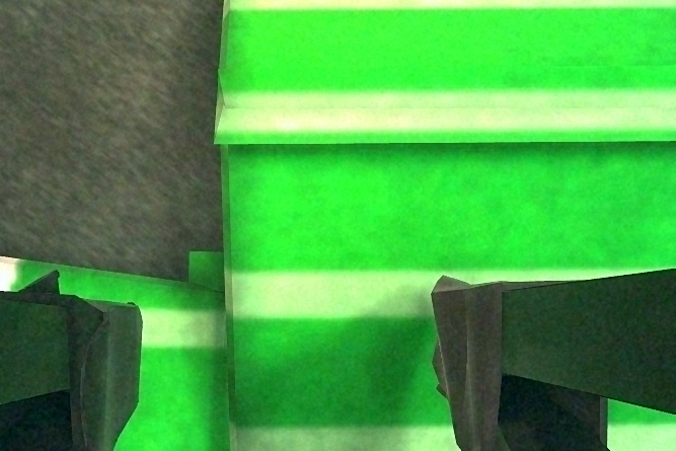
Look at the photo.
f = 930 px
Measure how far the spot at (207, 393) is from the gripper's fingertips.

1.3 inches

Measure how far the spot at (317, 397) is from the gripper's fingertips.

0.6 inches

Measure how far the spot at (150, 34) is from the gripper's fingertips.

2.9 inches

